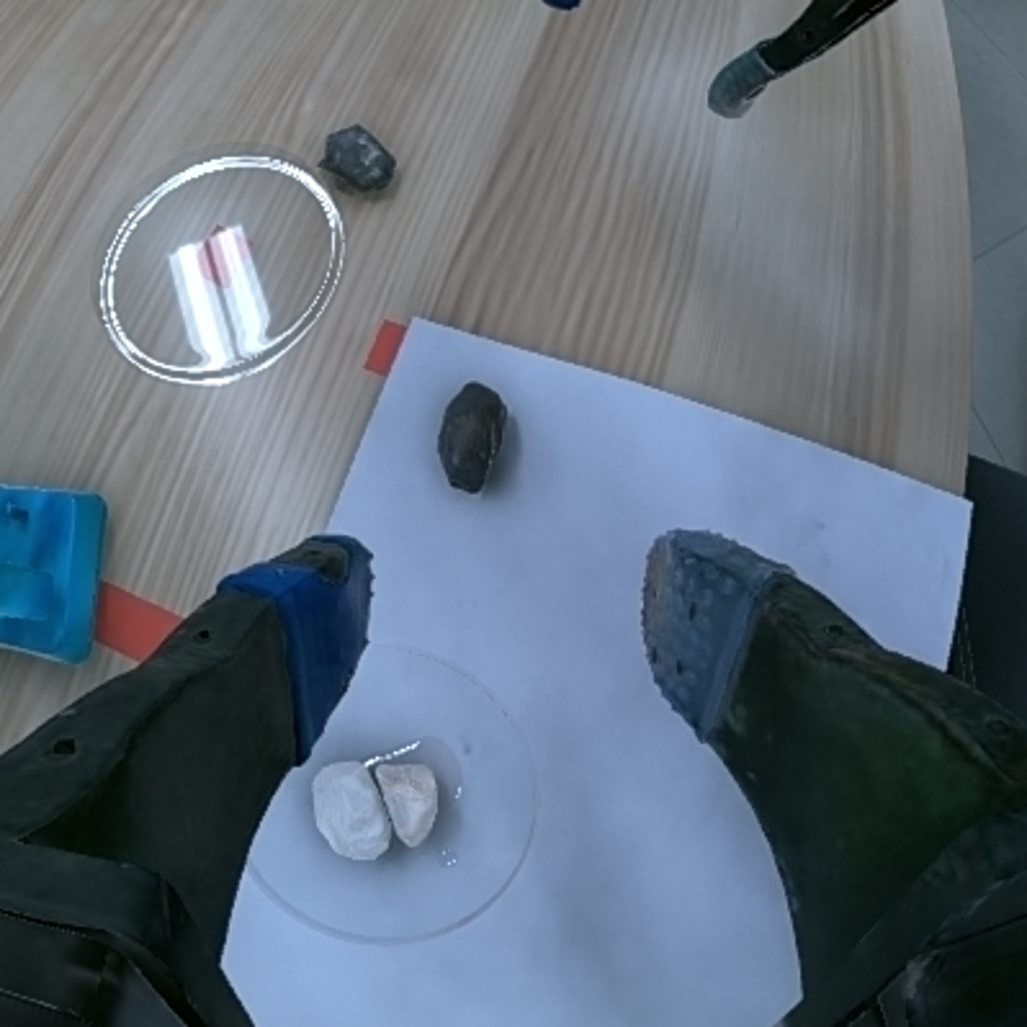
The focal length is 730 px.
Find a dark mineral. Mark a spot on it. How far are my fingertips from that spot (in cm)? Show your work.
Where the fingertips would meet: pixel (503, 546), depth: about 12.0 cm
Dark mineral: pixel (464, 454), depth: about 20.8 cm
Ahead = object depth - fingertip depth = 20.8 - 12.0 = 8.8 cm
Right of the fingertips: about -0.4 cm
Down from the fingertips: about -1.2 cm
Total distance = sqrt(ahead^2 + right^2 + down^2) = sqrt(8.8^2 + (-0.4)^2 + (-1.2)^2) = 8.9 cm
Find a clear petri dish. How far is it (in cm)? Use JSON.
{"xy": [176, 281], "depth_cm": 25.2}
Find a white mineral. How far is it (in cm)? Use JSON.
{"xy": [356, 796], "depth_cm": 18.0}
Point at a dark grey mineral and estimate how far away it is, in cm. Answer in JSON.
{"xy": [348, 163], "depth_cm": 25.1}
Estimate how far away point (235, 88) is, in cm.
28.4
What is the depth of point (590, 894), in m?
0.184
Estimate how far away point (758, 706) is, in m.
0.086
